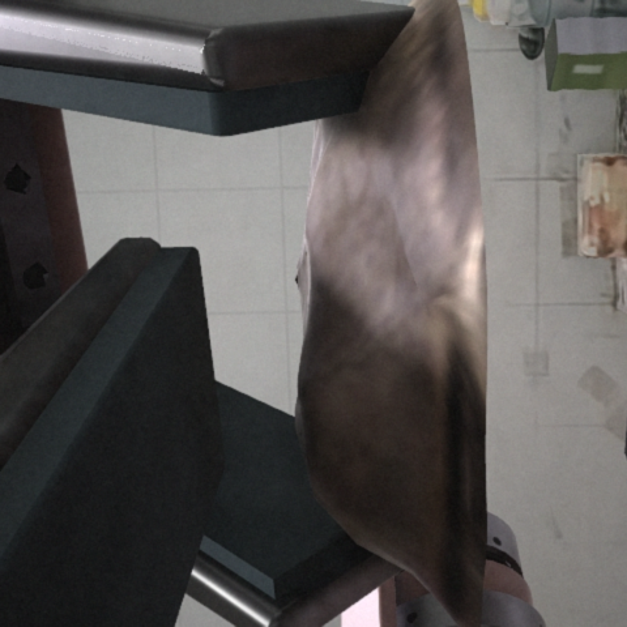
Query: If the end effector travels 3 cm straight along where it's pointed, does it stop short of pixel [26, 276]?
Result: Yes.
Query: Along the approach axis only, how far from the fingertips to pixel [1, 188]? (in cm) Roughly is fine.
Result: About 6 cm.
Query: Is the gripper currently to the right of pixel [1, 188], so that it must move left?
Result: Yes.
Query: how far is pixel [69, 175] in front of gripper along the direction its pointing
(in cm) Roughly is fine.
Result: About 7 cm.
